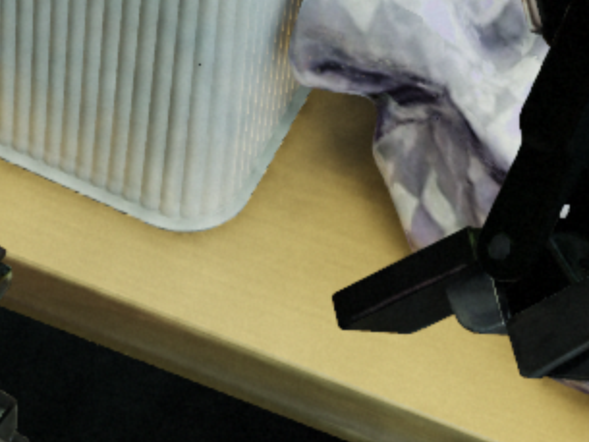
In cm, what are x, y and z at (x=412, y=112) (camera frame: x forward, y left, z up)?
(72.8, -4.0, 3.7)

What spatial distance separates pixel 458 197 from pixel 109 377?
0.861 meters

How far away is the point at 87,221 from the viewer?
2.482 feet

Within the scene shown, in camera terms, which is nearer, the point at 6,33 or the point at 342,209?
the point at 6,33

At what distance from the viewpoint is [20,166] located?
0.763 metres

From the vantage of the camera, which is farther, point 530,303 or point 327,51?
point 327,51

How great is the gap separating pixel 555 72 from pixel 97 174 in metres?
0.407

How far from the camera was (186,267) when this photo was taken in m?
0.751

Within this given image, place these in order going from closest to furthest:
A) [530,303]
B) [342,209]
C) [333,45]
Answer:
[530,303]
[333,45]
[342,209]

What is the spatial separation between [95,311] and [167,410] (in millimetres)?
807

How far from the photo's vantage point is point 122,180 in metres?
0.752

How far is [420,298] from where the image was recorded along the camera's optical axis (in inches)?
15.53

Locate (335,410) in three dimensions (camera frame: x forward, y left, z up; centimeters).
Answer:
(74.7, -1.4, -6.7)

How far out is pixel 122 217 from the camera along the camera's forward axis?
0.759 meters

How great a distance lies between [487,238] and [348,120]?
422 mm

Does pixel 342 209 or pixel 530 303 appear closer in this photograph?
pixel 530 303

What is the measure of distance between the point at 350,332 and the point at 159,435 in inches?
32.06

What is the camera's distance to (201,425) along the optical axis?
1.550 m

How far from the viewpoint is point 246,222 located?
764 mm

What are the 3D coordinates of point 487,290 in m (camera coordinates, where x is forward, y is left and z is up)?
(0.382, -0.035, -0.013)

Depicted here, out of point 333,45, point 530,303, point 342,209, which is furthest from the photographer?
point 342,209

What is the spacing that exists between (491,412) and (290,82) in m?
0.144

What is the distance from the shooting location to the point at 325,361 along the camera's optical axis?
73.6 centimetres
